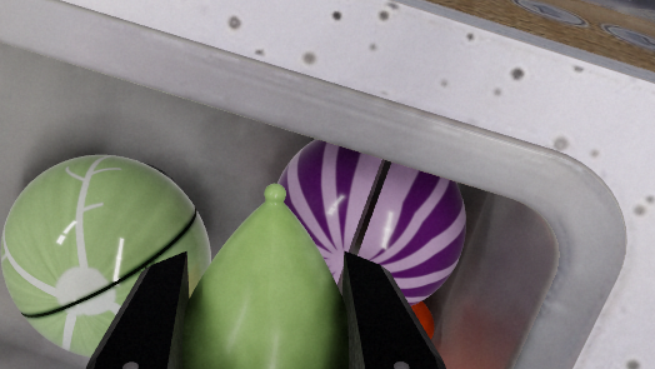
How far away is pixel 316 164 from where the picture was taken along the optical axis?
0.780 feet

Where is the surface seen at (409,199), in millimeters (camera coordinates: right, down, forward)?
(22, 4, 231)

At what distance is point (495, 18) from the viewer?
202mm

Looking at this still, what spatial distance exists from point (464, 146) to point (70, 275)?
0.407 feet

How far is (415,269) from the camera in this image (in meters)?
0.235

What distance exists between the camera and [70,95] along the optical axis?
0.277 meters

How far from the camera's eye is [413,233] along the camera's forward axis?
0.231 metres

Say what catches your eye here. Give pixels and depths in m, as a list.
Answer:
- green pear-shaped toy (270, 298): 0.154 m

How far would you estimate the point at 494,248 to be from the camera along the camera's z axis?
247mm

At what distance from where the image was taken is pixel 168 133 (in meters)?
0.279

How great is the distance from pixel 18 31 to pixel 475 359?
0.154 m

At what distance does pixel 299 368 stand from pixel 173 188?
0.387 ft

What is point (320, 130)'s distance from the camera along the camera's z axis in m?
0.193

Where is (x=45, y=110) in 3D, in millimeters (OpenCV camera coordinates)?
(-99, -26, 280)
